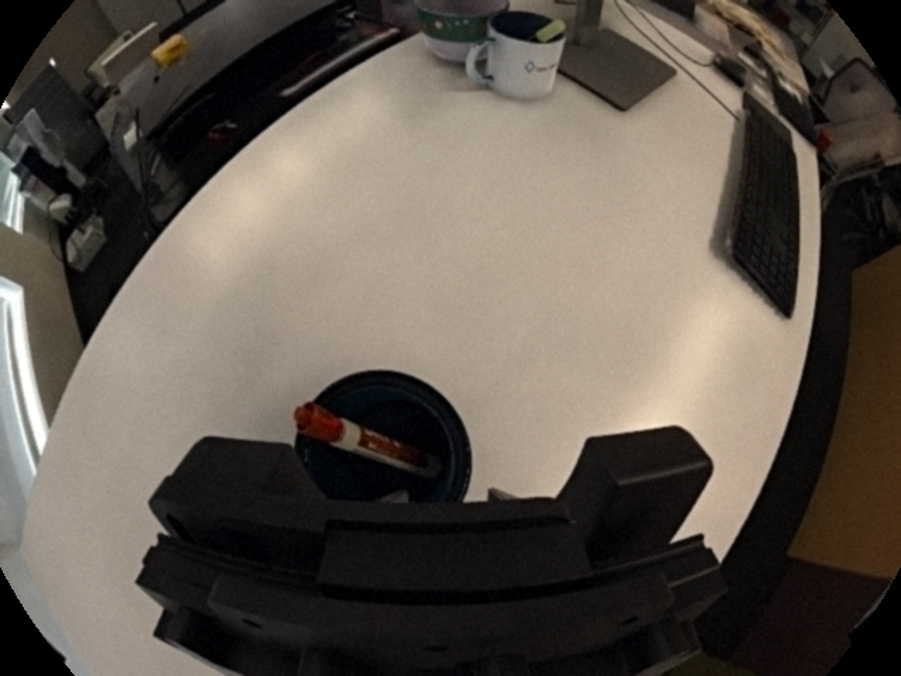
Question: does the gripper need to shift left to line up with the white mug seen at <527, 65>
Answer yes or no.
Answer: No.

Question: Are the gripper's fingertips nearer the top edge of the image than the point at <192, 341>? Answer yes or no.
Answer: No.

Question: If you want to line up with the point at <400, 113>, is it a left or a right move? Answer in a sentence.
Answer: Relative to my fingers, the point at <400, 113> is on my left.

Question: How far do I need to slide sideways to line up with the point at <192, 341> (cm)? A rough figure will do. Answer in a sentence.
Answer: Lining my fingers up with the point at <192, 341> takes a sideways move of 26 cm to the left.

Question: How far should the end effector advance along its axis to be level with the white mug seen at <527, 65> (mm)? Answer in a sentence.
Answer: Counting only the direction the gripper points, the white mug seen at <527, 65> is ahead of the jaw tips by 313 mm.

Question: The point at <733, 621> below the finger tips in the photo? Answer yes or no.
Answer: Yes.

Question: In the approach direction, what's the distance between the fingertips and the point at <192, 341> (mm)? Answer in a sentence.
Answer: For the fingertips to be even with the point at <192, 341>, the arm must advance 165 mm.

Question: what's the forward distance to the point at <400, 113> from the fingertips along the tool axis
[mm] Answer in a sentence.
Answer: The forward distance from the fingertips along the tool axis to the point at <400, 113> is 342 mm.

